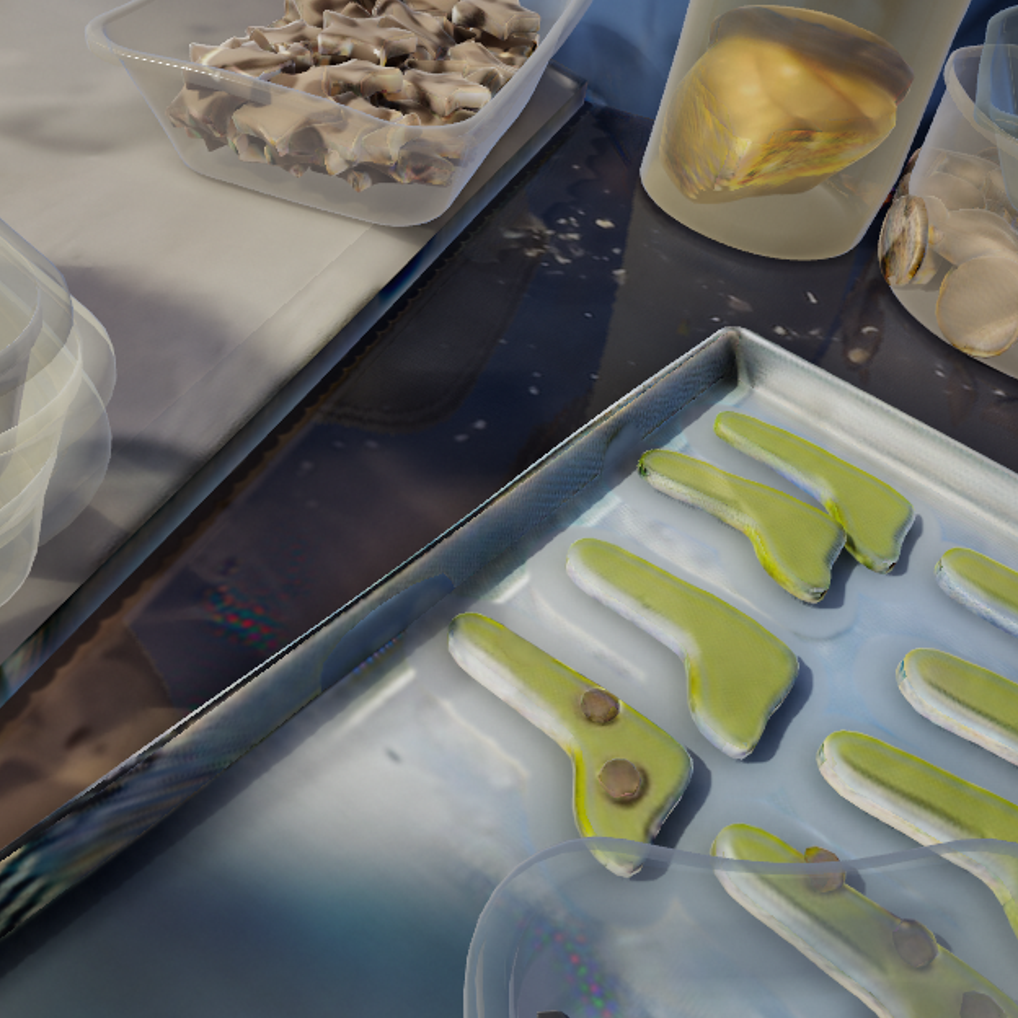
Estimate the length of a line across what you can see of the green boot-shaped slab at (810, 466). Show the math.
Physical size ~ 5.9 cm
Endpoints: (755, 417), (900, 546)
Size in pixels = sqrt((900 - 755)**2 + (546 - 417)**2) = 194 px
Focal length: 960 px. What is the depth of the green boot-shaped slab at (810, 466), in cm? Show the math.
Distance = focal length * physical size / size in pixels = 960 * 5.9 / 194 = 29.2 cm
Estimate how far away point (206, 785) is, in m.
0.20
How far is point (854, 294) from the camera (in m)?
0.37
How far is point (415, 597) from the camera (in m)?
0.23
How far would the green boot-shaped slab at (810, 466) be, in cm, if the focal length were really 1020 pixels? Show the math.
Distance = focal length * physical size / size in pixels = 1020 * 5.9 / 194 = 31.0 cm
